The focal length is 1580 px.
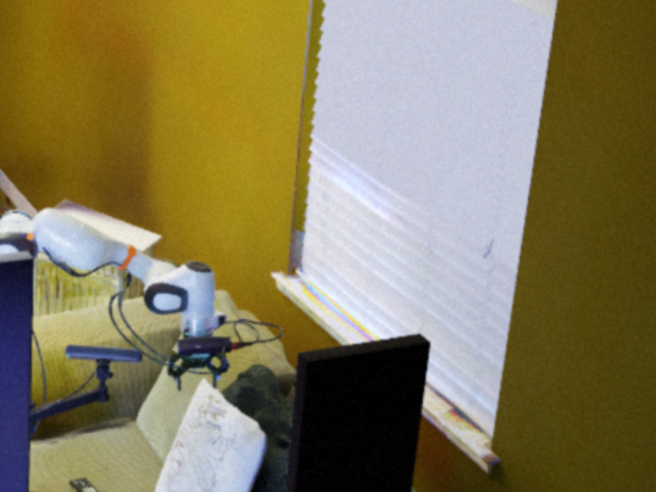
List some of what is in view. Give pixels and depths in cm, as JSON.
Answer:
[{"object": "white pillow", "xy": [212, 472], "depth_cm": 411.0}, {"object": "tv remote", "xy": [88, 489], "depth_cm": 469.0}]

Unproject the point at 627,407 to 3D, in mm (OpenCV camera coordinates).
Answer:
(698, 376, 3682)

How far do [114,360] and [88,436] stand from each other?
1.51 meters

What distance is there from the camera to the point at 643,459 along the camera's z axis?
143.76 inches

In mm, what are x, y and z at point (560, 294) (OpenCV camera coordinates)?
(568, 118, 3868)

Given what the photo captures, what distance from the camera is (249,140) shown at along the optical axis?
5340 mm

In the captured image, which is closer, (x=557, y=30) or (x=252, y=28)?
(x=557, y=30)

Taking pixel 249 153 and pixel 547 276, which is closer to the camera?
pixel 547 276

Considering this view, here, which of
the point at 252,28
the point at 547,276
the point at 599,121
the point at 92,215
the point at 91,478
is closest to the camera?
the point at 599,121

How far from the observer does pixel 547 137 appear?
3.84m

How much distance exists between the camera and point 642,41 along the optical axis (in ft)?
11.46

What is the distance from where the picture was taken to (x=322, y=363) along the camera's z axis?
2.33 m

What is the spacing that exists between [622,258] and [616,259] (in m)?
0.02

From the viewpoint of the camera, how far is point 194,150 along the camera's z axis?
5760 millimetres

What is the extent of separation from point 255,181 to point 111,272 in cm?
66.5

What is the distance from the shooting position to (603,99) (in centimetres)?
363.6

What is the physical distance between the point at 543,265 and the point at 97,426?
5.940 ft

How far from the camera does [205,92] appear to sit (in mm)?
5624
